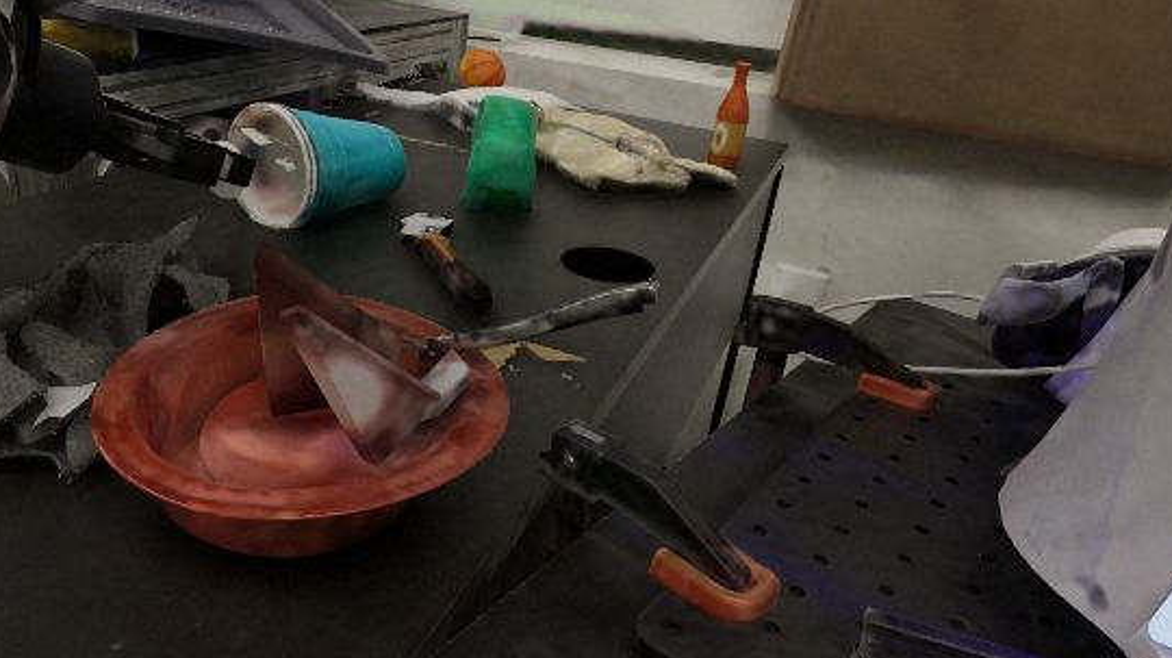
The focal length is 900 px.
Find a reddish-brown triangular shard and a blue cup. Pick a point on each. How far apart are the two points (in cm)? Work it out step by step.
Reddish-brown triangular shard: pixel (335, 346), depth ≈ 33.8 cm
Blue cup: pixel (346, 159), depth ≈ 69.3 cm
Difference in the image plane ≈ 15.8 cm
Depth difference = 69.3 − 33.8 = 35.5 cm
Distance = √(difference in the image plane² + depth difference²) = √(15.8² + 35.5²) = 38.9 cm
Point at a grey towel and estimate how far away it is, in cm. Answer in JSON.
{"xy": [27, 405], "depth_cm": 40.4}
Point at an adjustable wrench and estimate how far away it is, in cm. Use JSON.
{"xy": [432, 235], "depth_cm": 66.4}
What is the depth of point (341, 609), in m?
0.345
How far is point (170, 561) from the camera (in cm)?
36.1
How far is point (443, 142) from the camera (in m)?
0.964
